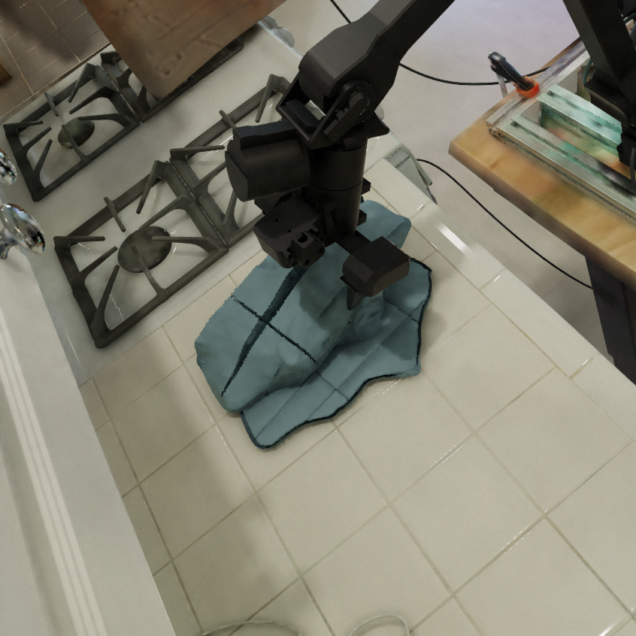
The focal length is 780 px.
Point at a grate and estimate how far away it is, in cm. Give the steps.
Location: (62, 243)
Endpoints: (72, 296), (197, 202)
Size in the image = sqrt((197 - 72)**2 + (296 - 202)**2) = 156 px
True size ~ 22.9 cm
Depth = focal length * true size / size in the image = 780 * 22.9 / 156 = 114.5 cm
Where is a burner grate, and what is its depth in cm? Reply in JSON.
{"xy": [142, 110], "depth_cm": 136.9}
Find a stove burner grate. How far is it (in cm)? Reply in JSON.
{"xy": [180, 161], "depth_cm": 125.7}
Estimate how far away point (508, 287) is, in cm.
89.6
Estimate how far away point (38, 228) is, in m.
0.41
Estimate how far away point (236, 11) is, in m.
1.33
